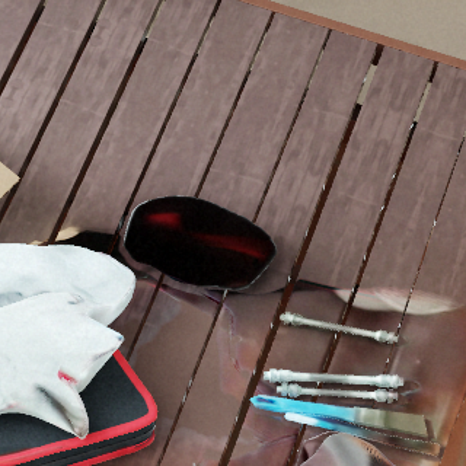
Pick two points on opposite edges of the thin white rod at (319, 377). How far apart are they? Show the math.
Actual size ≈ 15.9 cm
Opposite edges: (265, 375), (403, 381)
Size in the image = √((403 - 265)² + (381 - 375)²) = 138 px
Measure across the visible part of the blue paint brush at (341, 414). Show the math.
Actual size ≈ 20.1 cm
Opposite edges: (250, 401), (425, 426)
Size in the image = √((425 - 250)² + (426 - 401)²) = 177 px
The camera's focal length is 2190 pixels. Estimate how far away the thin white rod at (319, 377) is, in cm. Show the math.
Distance from the camera = focal length × actual size / size in the image = 2190 × 15.9 / 138 = 252.3 cm
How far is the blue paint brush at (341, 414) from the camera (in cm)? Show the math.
Distance from the camera = focal length × actual size / size in the image = 2190 × 20.1 / 177 = 248.7 cm
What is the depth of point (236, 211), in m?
2.641
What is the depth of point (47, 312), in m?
2.356
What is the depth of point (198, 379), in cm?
250.9
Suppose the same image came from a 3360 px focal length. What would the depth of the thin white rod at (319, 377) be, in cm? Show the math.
Distance from the camera = focal length × actual size / size in the image = 3360 × 15.9 / 138 = 387.1 cm
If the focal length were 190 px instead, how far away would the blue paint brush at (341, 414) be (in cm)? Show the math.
Distance from the camera = focal length × actual size / size in the image = 190 × 20.1 / 177 = 21.6 cm
